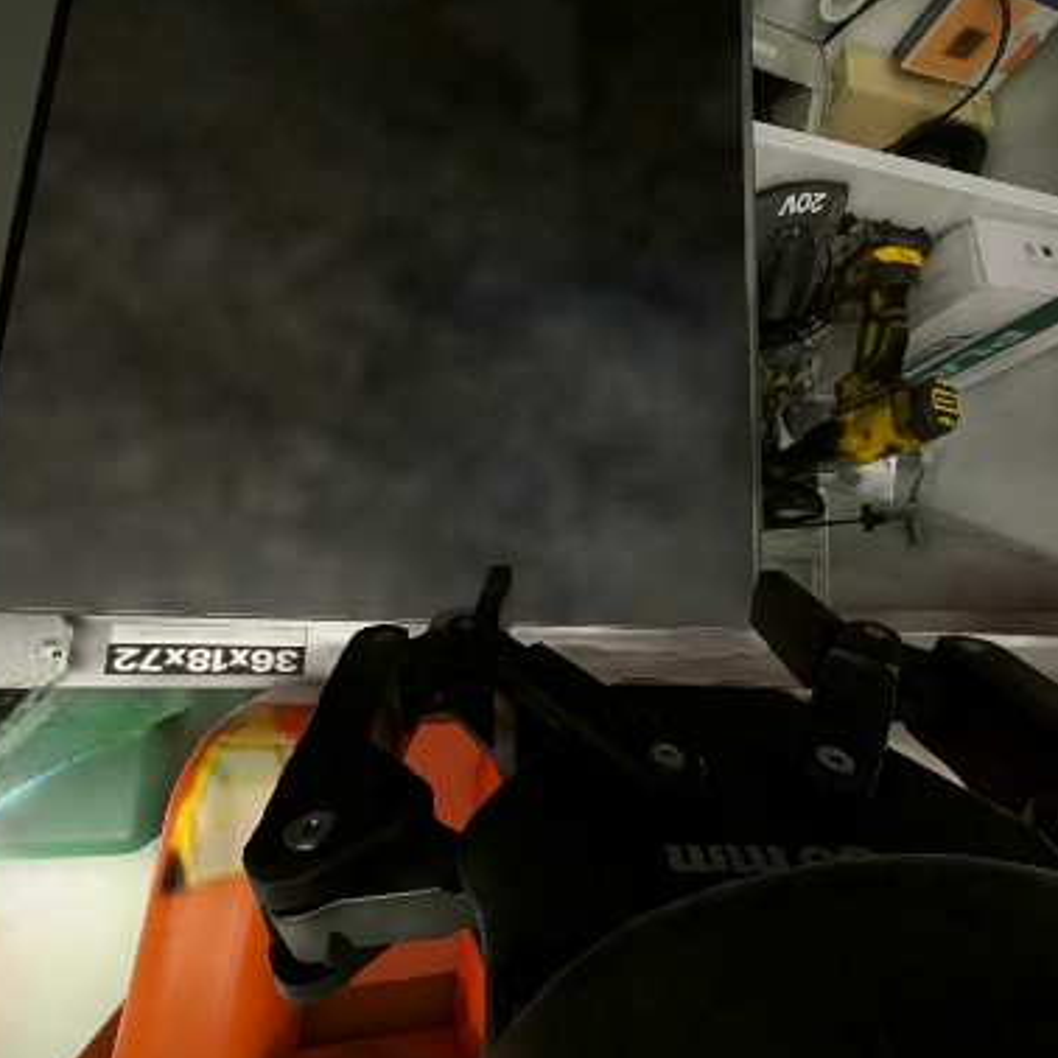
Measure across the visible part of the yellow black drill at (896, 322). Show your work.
Physical span: about 23.7 cm
Edges: (859, 466), (921, 227)
Apparent span = sqrt((921 - 859)^2 + (466 - 227)^2) = 247 px
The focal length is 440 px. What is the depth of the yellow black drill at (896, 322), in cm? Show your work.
Depth = focal length * physical span / apparent span = 440 * 23.7 / 247 = 42.2 cm
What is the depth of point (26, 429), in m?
0.204
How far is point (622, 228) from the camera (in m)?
0.278
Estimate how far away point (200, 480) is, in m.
0.216
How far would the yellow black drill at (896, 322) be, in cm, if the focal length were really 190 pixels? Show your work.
Depth = focal length * physical span / apparent span = 190 * 23.7 / 247 = 18.2 cm
